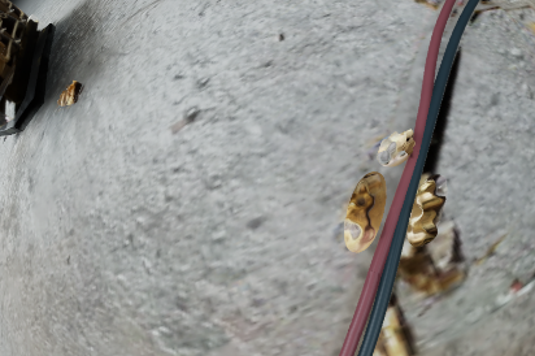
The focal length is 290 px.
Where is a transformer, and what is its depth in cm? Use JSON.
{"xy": [0, 37], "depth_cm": 48.2}
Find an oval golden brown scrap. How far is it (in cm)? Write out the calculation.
Location: (369, 208)
Opposite edges: (352, 251), (378, 173)
Apparent size = √((378 − 352)² + (251 − 173)²) = 82 px
Physical size ≈ 8.4 cm
Depth = focal length × physical size / apparent size = 290 × 8.4 / 82 = 29.7 cm
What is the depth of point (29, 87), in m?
0.615
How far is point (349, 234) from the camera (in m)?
0.287
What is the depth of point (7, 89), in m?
0.522
